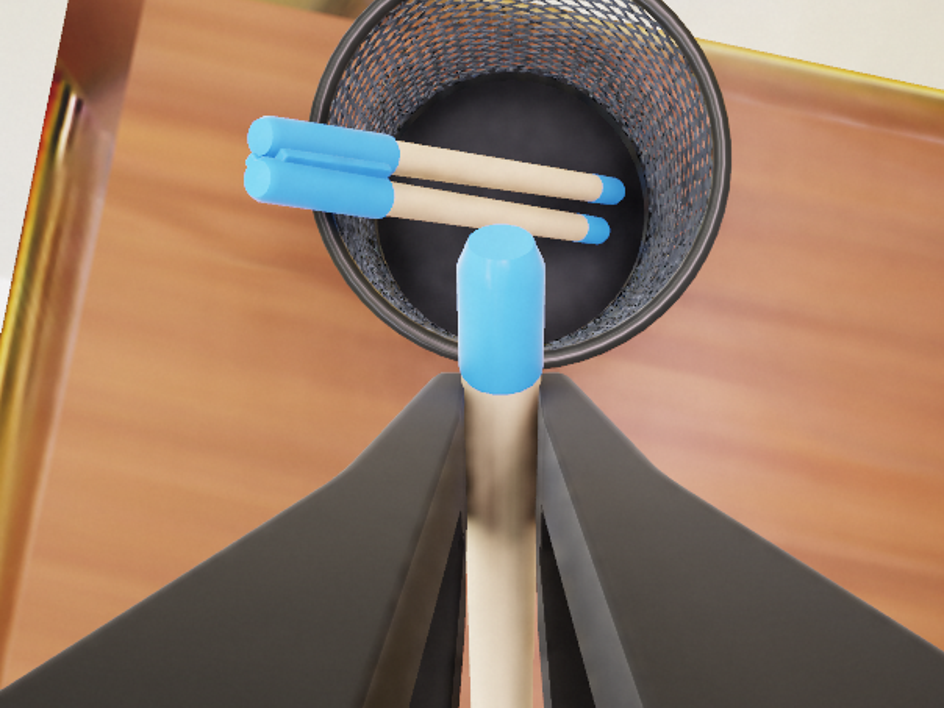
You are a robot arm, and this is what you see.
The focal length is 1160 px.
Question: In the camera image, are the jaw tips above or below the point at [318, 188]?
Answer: below

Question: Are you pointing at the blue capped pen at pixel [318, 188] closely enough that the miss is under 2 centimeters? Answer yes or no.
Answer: no

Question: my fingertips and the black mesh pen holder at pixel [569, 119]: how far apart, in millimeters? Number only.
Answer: 238

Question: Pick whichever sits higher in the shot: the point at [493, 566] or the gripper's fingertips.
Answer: the gripper's fingertips

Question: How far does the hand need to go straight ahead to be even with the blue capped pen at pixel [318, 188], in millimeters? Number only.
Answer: 117

